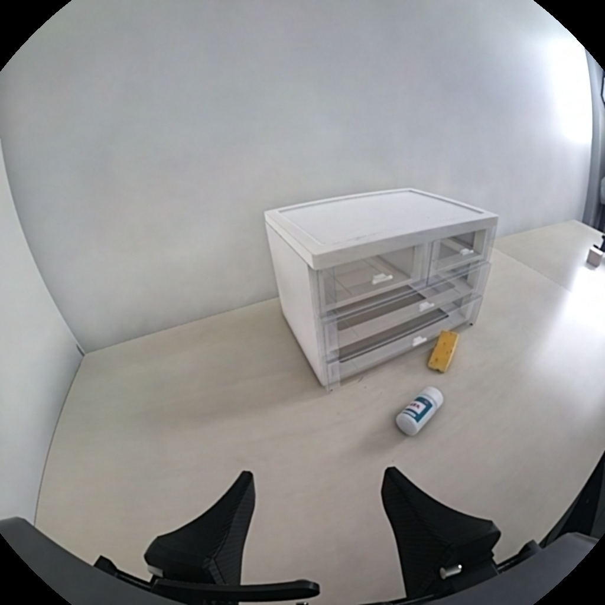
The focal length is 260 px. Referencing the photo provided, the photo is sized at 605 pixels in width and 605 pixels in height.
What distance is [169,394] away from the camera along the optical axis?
0.422 meters

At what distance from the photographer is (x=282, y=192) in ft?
1.733

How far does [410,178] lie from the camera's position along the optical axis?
0.598 m

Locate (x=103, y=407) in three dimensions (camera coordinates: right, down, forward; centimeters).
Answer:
(-40.4, 21.3, 39.6)

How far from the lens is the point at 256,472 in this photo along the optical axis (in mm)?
296

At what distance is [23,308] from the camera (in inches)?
13.17

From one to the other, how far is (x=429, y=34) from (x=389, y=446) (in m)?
0.947

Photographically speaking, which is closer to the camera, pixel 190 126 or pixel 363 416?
pixel 363 416

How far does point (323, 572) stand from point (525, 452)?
0.309 metres

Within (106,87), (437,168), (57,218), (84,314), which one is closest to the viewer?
(106,87)

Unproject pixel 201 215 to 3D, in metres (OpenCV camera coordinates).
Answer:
(-0.210, -0.182, 0.499)

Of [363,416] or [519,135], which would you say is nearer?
[363,416]

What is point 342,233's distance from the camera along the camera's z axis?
1.053 ft

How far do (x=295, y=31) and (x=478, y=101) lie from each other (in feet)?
1.944

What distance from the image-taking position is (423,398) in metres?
0.320

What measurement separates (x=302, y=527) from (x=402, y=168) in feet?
2.443

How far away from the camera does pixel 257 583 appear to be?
16.7cm
